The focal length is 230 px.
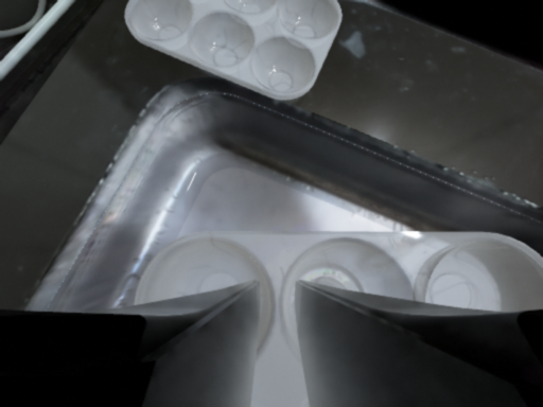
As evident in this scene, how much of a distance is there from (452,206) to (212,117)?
0.273 metres

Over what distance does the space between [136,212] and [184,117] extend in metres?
0.108

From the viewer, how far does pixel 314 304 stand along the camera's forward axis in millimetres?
52

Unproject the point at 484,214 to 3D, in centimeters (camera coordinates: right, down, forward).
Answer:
(21.6, 1.1, 23.7)

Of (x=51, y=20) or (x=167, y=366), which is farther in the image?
(x=51, y=20)

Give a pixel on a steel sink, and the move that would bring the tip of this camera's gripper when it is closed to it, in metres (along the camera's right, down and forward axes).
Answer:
[149,159], offset (-0.118, -0.075, 0.133)

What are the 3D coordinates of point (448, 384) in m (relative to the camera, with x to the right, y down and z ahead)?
(0.011, 0.012, 0.015)

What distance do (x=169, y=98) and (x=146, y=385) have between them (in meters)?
0.214

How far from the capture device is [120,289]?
0.847 ft

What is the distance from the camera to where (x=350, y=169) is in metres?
0.260

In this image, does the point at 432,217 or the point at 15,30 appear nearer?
the point at 15,30

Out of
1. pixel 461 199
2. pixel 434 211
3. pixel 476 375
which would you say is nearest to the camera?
pixel 476 375

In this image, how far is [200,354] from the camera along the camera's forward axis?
22 millimetres

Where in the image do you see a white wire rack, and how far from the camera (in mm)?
(34, 37), 163 mm

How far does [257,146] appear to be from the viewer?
0.960 feet

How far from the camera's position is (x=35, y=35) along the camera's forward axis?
0.163 m

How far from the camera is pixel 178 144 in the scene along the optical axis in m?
0.259

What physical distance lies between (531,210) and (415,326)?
0.265m

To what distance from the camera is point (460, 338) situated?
1.5cm
